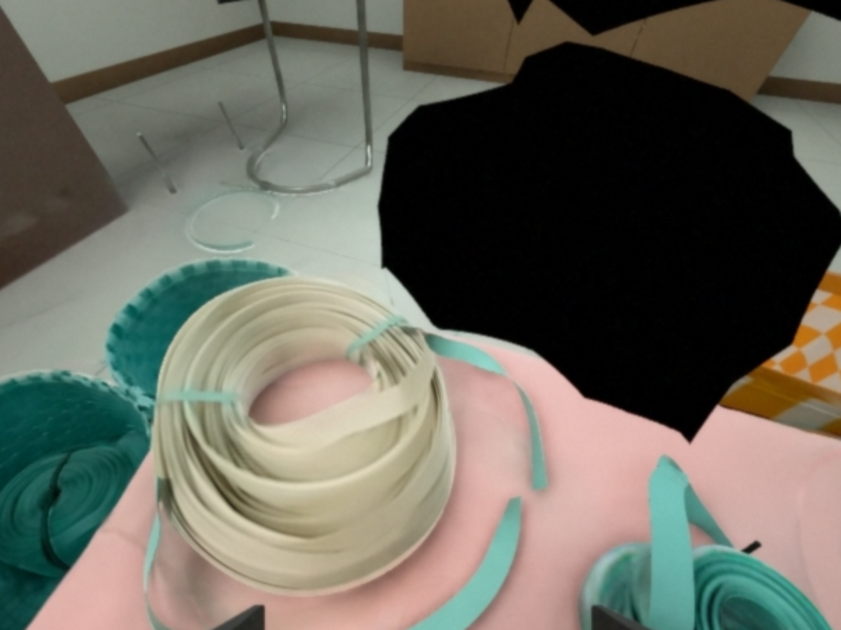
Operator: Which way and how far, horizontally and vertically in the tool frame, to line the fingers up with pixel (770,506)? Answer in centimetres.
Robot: Right 24.7 centimetres, then down 3.2 centimetres
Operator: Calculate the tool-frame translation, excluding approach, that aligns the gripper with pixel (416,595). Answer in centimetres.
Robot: Left 0.1 centimetres, then down 6.8 centimetres
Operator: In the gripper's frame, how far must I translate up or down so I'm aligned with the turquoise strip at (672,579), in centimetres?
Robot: Down 2.4 centimetres
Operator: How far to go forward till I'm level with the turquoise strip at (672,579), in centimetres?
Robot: 5.6 centimetres
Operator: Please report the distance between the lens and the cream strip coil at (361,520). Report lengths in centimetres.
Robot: 16.2 centimetres
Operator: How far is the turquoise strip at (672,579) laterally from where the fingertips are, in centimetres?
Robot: Right 11.2 centimetres
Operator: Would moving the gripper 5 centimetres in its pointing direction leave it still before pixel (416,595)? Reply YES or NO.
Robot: YES
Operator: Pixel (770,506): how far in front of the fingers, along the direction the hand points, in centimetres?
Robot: 14.3 centimetres
